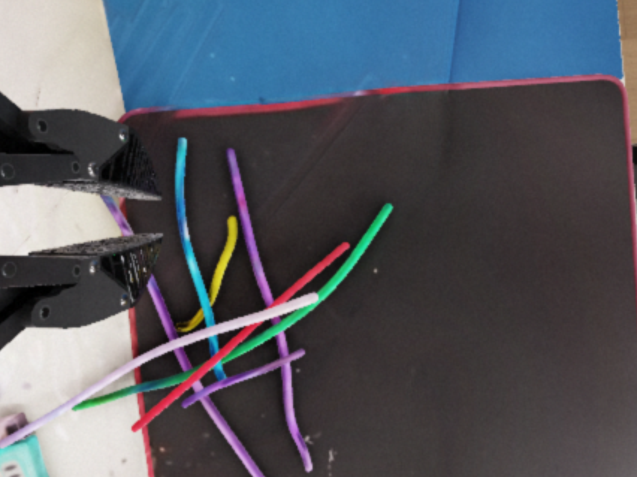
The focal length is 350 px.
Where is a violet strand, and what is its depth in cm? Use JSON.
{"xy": [296, 355], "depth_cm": 25.3}
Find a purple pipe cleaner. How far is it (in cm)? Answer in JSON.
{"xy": [244, 211], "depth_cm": 25.3}
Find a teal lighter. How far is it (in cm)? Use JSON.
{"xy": [23, 461], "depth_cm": 25.7}
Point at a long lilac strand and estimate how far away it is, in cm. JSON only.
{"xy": [196, 335], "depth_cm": 24.1}
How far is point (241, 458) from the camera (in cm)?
26.2
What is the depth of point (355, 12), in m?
0.265
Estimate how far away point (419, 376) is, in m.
0.274
